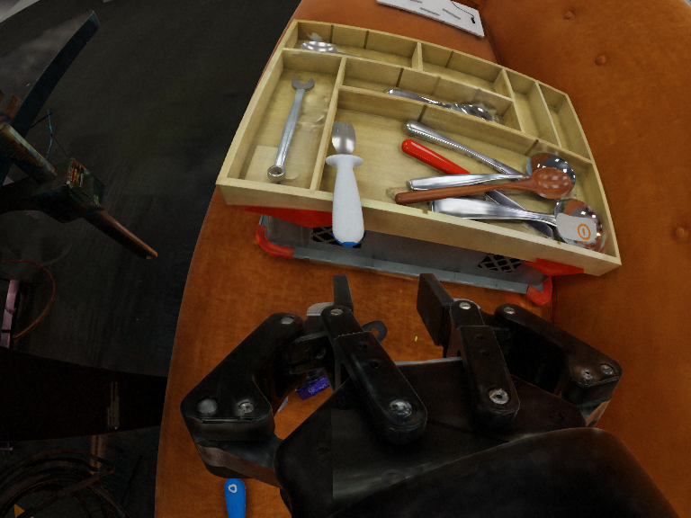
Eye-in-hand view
camera-to-silver serving utensil at (430, 182) distance: 0.32 m
depth of the coiled cable at (103, 472): 0.19 m
the brown spoon at (551, 176) camera distance: 0.33 m
Euclidean distance point (137, 244) to the brown spoon at (551, 176): 0.46 m
point (187, 235) depth from viewpoint: 0.89 m
the silver combination wrench at (288, 136) camera depth: 0.32 m
farther one between point (137, 244) and point (228, 330): point (228, 330)
